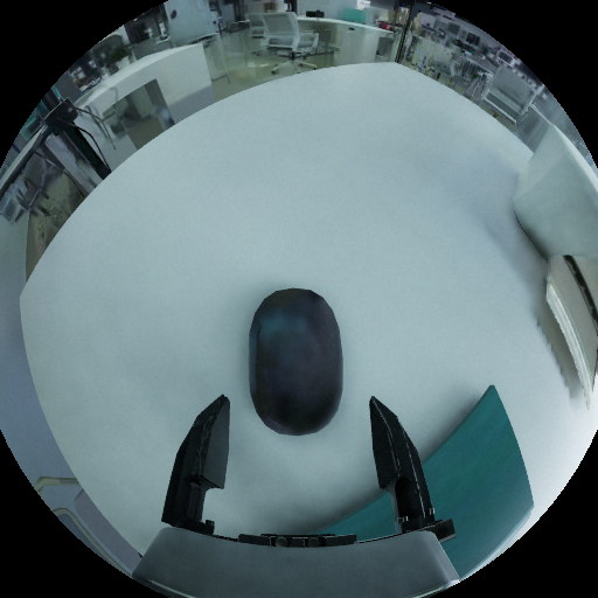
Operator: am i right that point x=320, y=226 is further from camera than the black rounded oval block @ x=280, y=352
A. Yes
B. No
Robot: A
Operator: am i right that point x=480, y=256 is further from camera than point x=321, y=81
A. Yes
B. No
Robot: B
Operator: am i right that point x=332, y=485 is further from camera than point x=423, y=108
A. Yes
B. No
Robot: B
